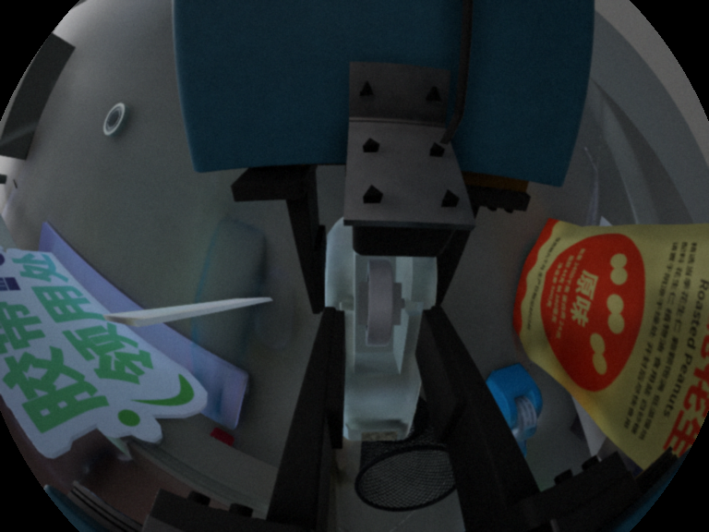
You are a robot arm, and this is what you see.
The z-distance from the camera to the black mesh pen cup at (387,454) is six inches.
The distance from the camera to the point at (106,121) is eight inches.
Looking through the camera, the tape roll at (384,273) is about four inches away.
